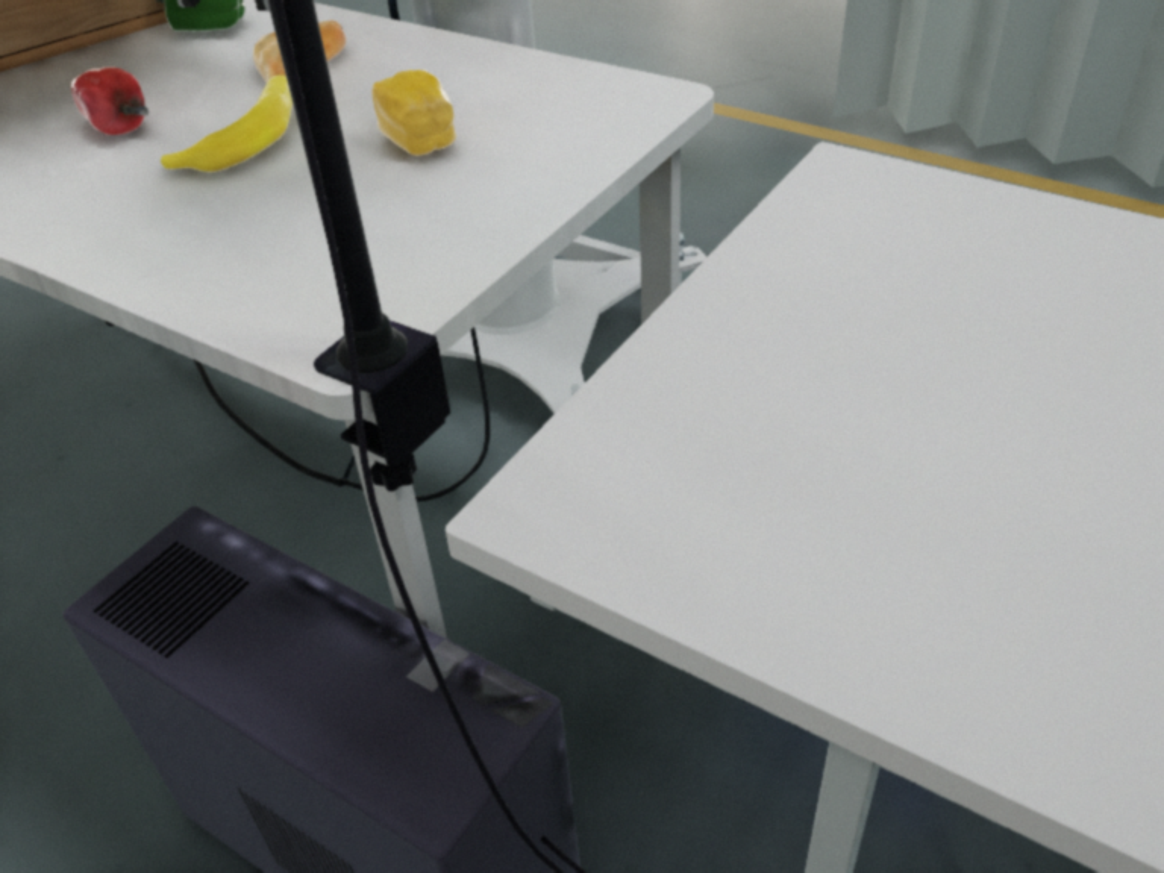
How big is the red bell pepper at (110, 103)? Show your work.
Actual size ~ 7.0 cm
Endpoints: (98, 68), (121, 134)
Apparent size = sqrt((121 - 98)**2 + (134 - 68)**2) = 70 px
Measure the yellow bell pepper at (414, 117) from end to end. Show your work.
Actual size ~ 8.6 cm
Endpoints: (406, 71), (422, 154)
Apparent size = sqrt((422 - 406)**2 + (154 - 71)**2) = 85 px
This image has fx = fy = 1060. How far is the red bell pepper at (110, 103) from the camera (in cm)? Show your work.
Depth = focal length * actual size / apparent size = 1060 * 7.0 / 70 = 106.0 cm
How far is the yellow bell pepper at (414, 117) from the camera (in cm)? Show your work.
Depth = focal length * actual size / apparent size = 1060 * 8.6 / 85 = 107.2 cm
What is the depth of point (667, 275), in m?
1.27
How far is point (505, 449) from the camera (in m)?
1.85
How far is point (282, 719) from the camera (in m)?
0.97
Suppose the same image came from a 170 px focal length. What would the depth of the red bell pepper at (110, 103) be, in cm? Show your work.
Depth = focal length * actual size / apparent size = 170 * 7.0 / 70 = 17.0 cm
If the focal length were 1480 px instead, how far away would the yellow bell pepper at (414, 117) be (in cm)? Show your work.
Depth = focal length * actual size / apparent size = 1480 * 8.6 / 85 = 149.7 cm
